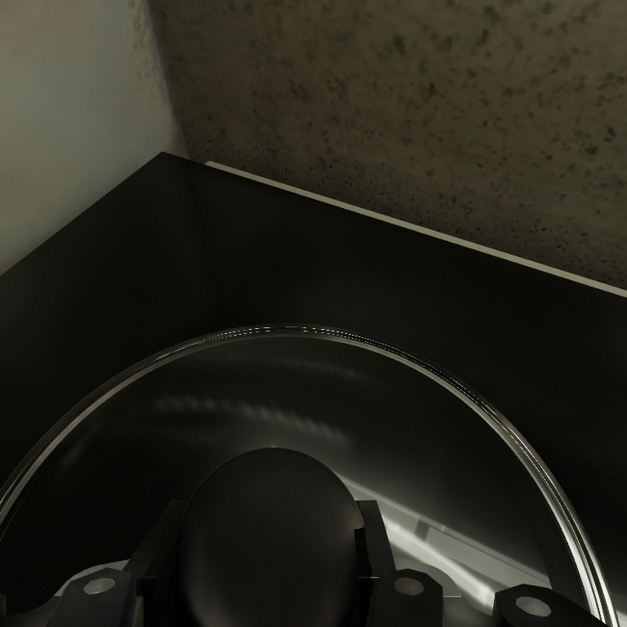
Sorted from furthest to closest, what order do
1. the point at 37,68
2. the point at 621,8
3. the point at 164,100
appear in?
the point at 164,100
the point at 37,68
the point at 621,8

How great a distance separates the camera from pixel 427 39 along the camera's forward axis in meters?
0.29

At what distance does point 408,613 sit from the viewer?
73 millimetres

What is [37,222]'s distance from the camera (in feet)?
1.10

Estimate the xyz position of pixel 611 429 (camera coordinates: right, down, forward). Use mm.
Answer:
(142, 55, 223)

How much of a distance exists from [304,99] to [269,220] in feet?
0.36

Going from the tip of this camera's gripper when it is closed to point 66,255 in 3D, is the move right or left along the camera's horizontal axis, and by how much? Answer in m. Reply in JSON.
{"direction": "left", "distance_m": 0.146}

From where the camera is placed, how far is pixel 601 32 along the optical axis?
0.25 metres

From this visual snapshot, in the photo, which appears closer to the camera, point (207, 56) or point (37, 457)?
point (37, 457)

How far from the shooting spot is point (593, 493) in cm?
20.4

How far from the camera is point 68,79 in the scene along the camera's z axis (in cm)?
31.9

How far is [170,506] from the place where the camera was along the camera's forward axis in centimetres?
11.8

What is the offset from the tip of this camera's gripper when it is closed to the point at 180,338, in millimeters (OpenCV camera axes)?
(-62, -46, 130)

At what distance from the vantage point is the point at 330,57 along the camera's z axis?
326mm

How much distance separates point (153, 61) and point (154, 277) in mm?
208

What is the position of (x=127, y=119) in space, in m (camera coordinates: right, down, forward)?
(-0.149, -0.156, 0.378)

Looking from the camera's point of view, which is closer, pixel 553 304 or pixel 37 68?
pixel 553 304

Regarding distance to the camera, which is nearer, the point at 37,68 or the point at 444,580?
the point at 444,580

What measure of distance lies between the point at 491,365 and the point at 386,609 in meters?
0.19

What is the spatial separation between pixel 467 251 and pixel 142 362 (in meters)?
0.21

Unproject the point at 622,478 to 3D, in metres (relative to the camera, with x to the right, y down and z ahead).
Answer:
(0.137, 0.073, 0.208)

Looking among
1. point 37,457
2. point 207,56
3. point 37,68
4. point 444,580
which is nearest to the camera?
point 444,580

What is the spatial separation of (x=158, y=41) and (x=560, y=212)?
33.6cm

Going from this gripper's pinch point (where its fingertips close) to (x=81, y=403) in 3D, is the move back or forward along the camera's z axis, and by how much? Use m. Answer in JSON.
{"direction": "forward", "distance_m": 0.048}

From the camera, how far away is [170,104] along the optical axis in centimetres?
41.5

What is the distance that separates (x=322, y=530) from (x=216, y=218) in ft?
0.83

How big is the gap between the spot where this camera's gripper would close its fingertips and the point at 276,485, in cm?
2.4
